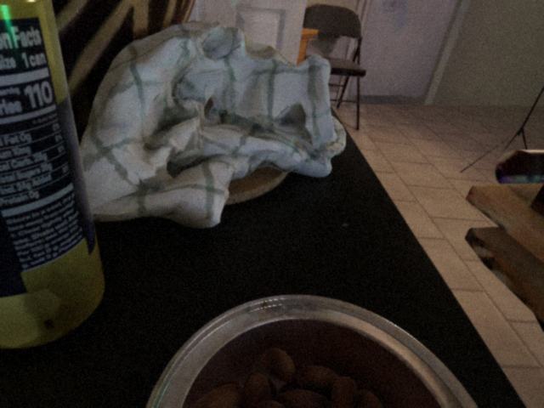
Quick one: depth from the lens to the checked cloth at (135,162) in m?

0.207 m

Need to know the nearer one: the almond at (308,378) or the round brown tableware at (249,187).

The almond

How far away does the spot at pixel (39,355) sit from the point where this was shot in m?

0.154 m

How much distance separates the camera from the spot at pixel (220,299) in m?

0.192 m

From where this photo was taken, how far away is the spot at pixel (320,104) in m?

0.276 m

